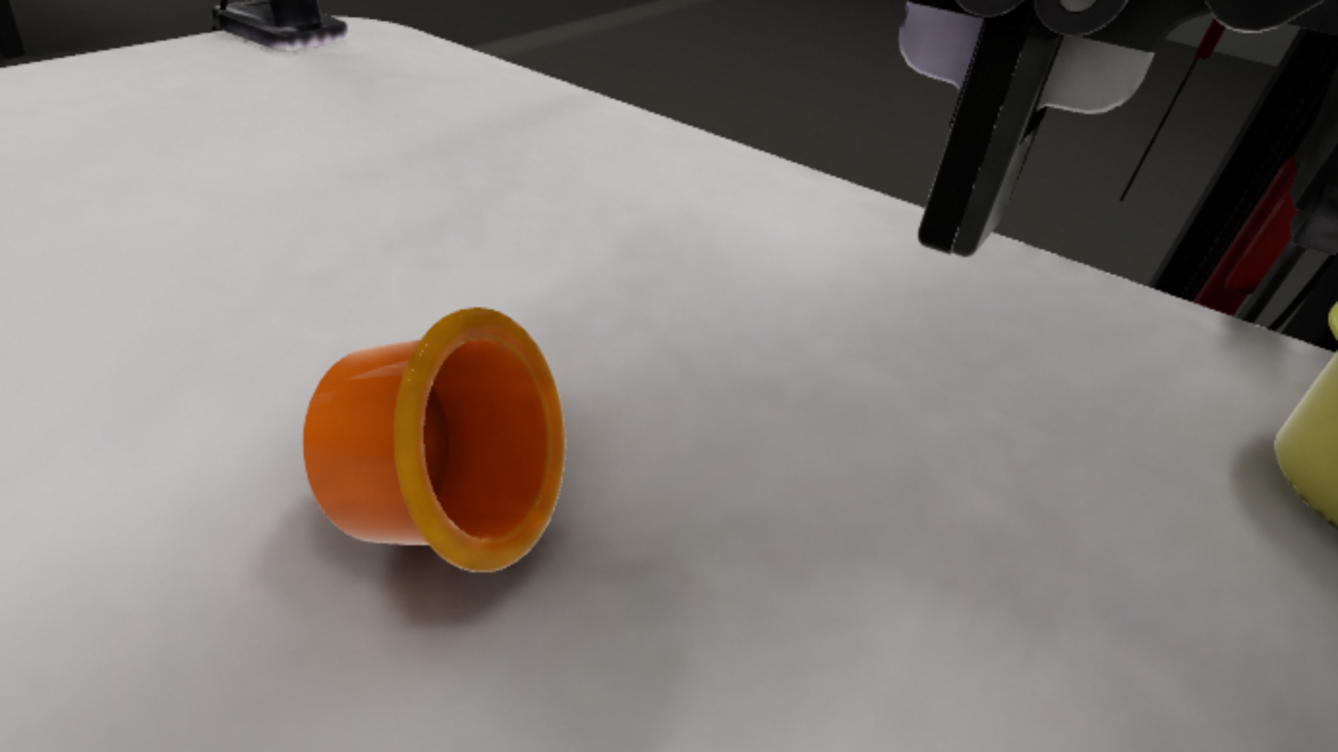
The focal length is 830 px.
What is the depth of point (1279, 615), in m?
0.196
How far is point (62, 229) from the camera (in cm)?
26.2
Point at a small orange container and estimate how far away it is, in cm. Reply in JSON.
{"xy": [376, 422], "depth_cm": 14.9}
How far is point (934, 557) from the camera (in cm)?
19.7
